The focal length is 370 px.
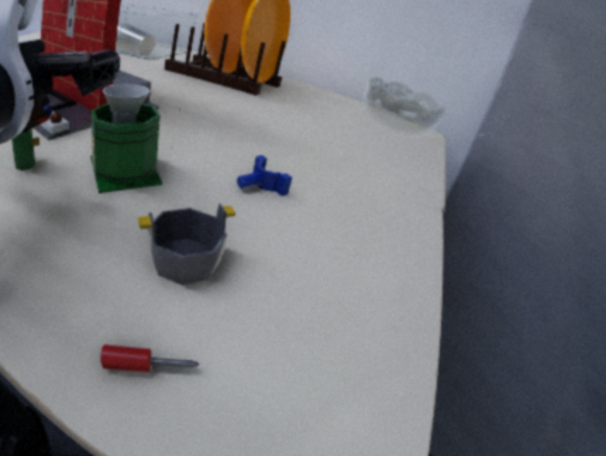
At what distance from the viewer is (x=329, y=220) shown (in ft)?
1.154

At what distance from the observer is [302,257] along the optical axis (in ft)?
0.975

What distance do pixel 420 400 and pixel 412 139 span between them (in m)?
0.540

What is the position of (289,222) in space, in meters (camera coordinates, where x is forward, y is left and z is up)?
(0.334, 0.012, 0.005)

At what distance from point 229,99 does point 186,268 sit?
0.430 metres

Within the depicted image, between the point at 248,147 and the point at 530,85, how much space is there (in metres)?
0.567

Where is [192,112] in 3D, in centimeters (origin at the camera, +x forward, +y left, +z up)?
(50.0, 16.0, 16.6)

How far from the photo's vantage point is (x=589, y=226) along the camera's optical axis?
1.726 feet

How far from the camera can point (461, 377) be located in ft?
2.674

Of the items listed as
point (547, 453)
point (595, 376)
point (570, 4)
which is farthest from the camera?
point (547, 453)

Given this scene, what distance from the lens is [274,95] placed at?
663 millimetres

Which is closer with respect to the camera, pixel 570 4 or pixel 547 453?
pixel 570 4

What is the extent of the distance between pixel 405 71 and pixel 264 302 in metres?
0.666

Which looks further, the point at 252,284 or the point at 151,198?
the point at 151,198

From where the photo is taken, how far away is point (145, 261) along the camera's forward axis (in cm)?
24.8

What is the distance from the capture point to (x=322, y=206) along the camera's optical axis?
1.214 ft

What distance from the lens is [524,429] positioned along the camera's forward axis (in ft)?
2.140
